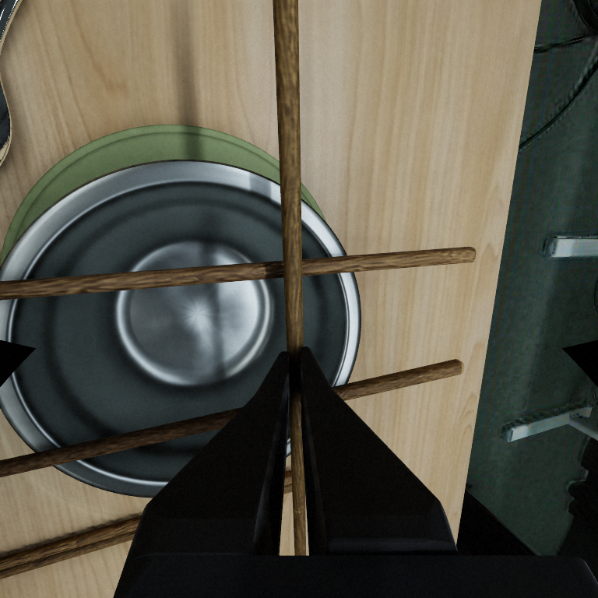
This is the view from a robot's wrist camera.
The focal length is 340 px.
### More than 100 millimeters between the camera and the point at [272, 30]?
yep

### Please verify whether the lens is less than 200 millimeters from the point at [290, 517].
nope

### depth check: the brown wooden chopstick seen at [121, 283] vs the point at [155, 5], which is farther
the point at [155, 5]

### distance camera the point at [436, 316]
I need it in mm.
That's 242 millimeters.

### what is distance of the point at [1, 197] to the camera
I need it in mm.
142 millimeters.

